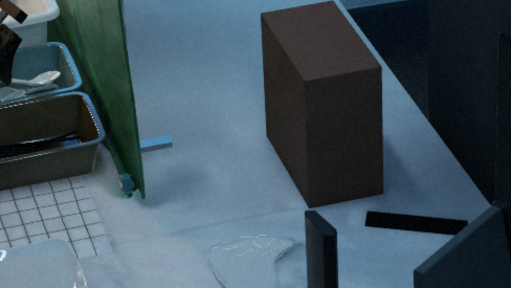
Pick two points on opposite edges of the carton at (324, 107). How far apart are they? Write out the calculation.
Physical span ≈ 42.5 cm
Endpoints: (319, 3), (329, 205)
Span in pixels = √((329 − 319)² + (205 − 3)²) = 202 px
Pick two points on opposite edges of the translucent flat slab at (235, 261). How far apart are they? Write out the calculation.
Physical span ≈ 13.2 cm
Endpoints: (209, 261), (277, 261)
Span in pixels = 277 − 209 = 68 px
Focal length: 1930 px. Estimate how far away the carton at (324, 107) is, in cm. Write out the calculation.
Depth = focal length × physical span / span in pixels = 1930 × 42.5 / 202 = 406.1 cm
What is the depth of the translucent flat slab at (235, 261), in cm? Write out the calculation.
Depth = focal length × physical span / span in pixels = 1930 × 13.2 / 68 = 374.6 cm
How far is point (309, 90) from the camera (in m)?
3.764
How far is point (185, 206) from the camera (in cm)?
393.3
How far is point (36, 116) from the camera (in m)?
4.173
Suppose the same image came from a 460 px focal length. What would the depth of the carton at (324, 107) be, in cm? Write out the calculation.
Depth = focal length × physical span / span in pixels = 460 × 42.5 / 202 = 96.8 cm
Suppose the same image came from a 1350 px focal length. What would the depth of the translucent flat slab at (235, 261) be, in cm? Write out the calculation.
Depth = focal length × physical span / span in pixels = 1350 × 13.2 / 68 = 262.1 cm
